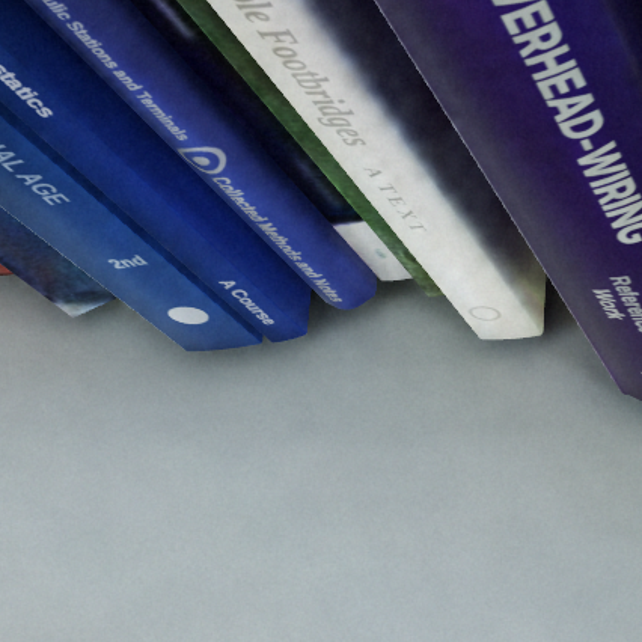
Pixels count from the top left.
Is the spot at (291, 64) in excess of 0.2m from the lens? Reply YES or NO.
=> YES
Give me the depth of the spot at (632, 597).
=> 0.403m
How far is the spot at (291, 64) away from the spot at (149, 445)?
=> 0.153m
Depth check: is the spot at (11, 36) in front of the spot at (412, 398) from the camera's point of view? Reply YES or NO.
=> YES
